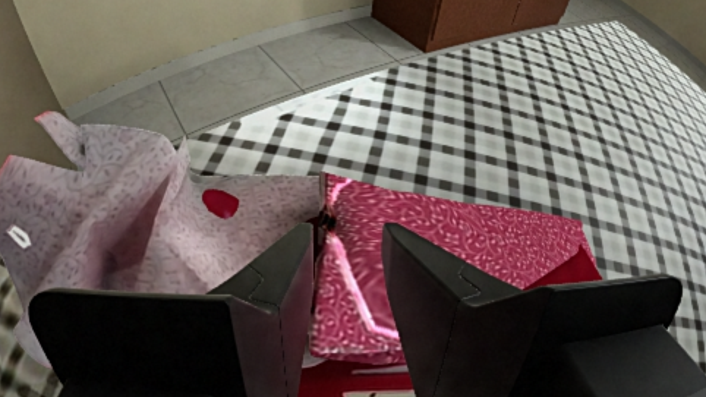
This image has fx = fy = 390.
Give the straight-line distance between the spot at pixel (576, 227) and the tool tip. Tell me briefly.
205 millimeters from the fingertips.
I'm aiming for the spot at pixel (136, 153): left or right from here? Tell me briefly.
Left, no doubt.
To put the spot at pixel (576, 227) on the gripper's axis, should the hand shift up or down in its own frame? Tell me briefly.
Shift down.
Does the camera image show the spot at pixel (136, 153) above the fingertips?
Yes.
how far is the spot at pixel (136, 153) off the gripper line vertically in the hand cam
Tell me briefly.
9 millimeters up in the wrist view.
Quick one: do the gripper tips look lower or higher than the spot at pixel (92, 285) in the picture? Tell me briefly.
In the picture, the gripper tips appear higher than the spot at pixel (92, 285).
